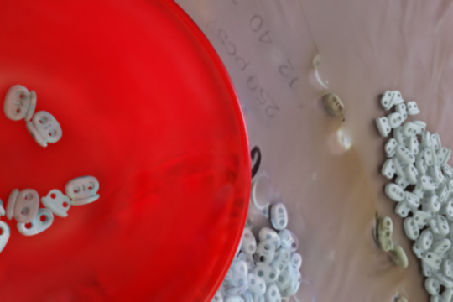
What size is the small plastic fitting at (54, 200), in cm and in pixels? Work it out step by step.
Real span ≈ 1.7 cm
Edges: (47, 194), (67, 210)
Span in pixels = √((67 - 47)² + (210 - 194)²) = 26 px
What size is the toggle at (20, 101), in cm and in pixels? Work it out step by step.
Real span ≈ 2.2 cm
Edges: (20, 85), (20, 118)
Span in pixels = 118 - 85 = 33 px
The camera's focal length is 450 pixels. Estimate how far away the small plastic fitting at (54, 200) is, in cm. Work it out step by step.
Distance = focal length × real span / span in pixels = 450 × 1.7 / 26 = 29.4 cm
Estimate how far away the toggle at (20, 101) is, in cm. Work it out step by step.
Distance = focal length × real span / span in pixels = 450 × 2.2 / 33 = 30.0 cm
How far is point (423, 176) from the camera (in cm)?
46.4
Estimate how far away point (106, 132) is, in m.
0.33
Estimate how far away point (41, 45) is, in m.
0.30
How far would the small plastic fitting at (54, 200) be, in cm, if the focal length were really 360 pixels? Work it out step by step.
Distance = focal length × real span / span in pixels = 360 × 1.7 / 26 = 23.5 cm
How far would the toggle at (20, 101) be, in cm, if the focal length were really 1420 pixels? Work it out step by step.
Distance = focal length × real span / span in pixels = 1420 × 2.2 / 33 = 94.7 cm
